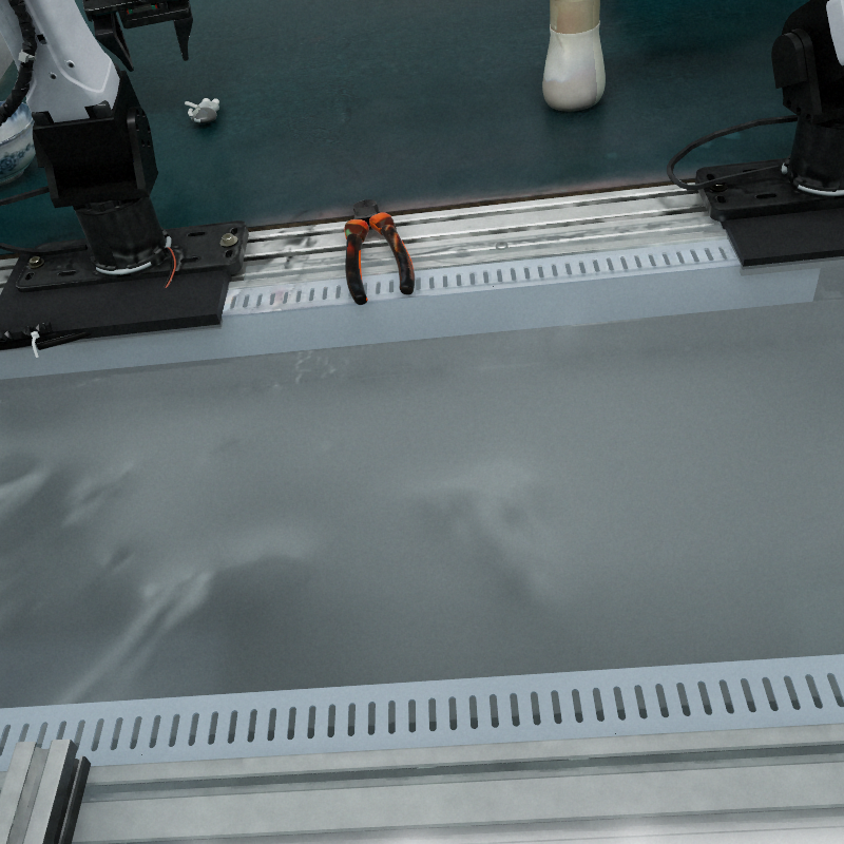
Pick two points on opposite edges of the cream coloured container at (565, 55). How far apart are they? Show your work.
Real size ≈ 5.4 cm
Edge pixels: (546, 55), (602, 55)
Apparent size = 602 − 546 = 56 px
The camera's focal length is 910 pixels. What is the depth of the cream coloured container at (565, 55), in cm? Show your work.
Depth = focal length × real size / apparent size = 910 × 5.4 / 56 = 87.8 cm
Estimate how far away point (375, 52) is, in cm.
108.3
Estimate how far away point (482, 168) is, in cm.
86.2
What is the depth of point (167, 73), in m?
1.12
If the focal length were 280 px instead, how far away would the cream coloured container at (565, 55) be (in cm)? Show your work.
Depth = focal length × real size / apparent size = 280 × 5.4 / 56 = 27.0 cm
